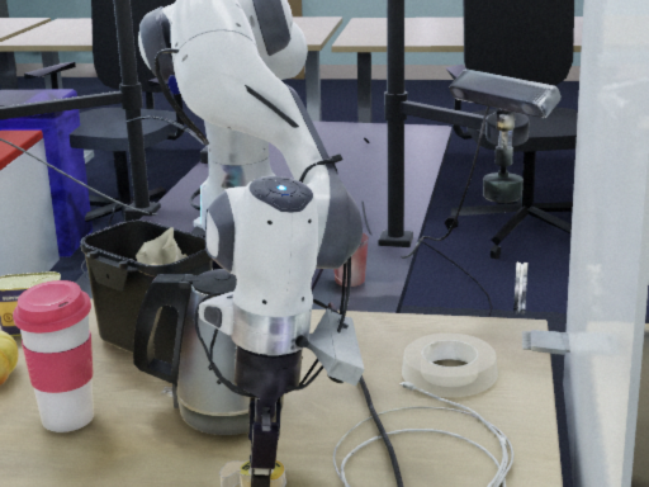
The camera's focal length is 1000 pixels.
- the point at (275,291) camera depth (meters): 1.05
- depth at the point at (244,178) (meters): 1.77
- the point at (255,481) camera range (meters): 1.14
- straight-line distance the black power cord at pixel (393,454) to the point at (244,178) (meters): 0.72
